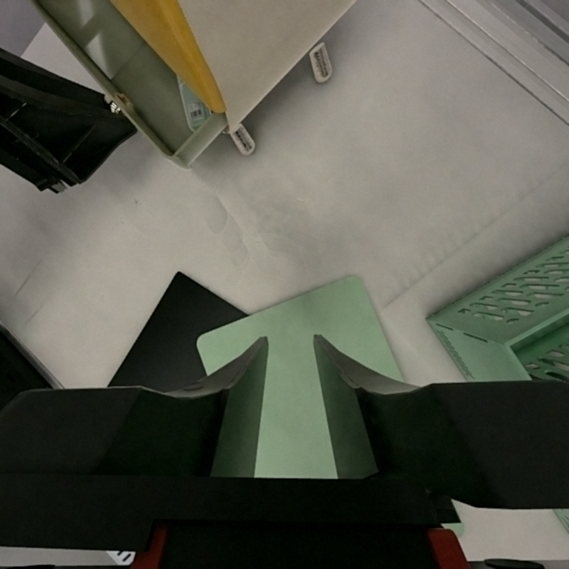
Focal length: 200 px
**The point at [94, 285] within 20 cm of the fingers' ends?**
no

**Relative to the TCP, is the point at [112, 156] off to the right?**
no

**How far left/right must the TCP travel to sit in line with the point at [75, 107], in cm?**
About 17 cm left.

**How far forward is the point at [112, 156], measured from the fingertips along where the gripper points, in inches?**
Around 9 in to go.

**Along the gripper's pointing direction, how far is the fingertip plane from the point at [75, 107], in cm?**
Roughly 14 cm.

